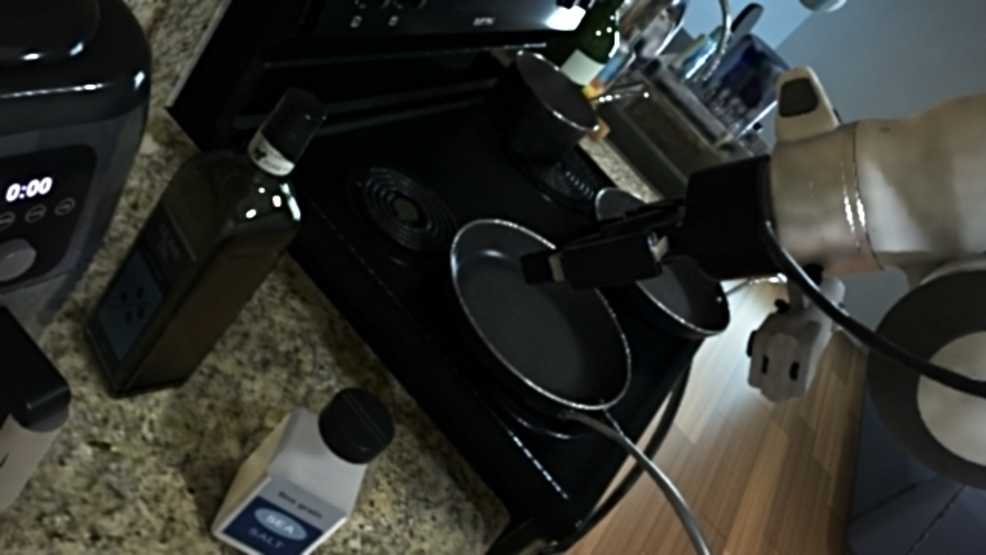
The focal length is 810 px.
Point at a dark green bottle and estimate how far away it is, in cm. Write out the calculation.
Location: (222, 224)
Edge pixels: (143, 223), (249, 298)
Apparent size = sqrt((249 - 143)^2 + (298 - 223)^2) = 130 px
Real size ≈ 9.6 cm
Depth = focal length * real size / apparent size = 810 * 9.6 / 130 = 59.8 cm
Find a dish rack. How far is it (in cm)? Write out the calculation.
Location: (720, 134)
Edge pixels: (691, 126), (720, 98)
Apparent size = sqrt((720 - 691)^2 + (126 - 98)^2) = 40 px
Real size ≈ 11.2 cm
Depth = focal length * real size / apparent size = 810 * 11.2 / 40 = 226.8 cm
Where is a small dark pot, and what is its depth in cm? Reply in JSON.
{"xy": [550, 125], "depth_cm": 125.8}
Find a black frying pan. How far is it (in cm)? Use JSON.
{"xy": [518, 333], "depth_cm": 97.7}
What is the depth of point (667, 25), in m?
2.22
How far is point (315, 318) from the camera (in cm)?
87.1
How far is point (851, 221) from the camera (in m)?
0.44
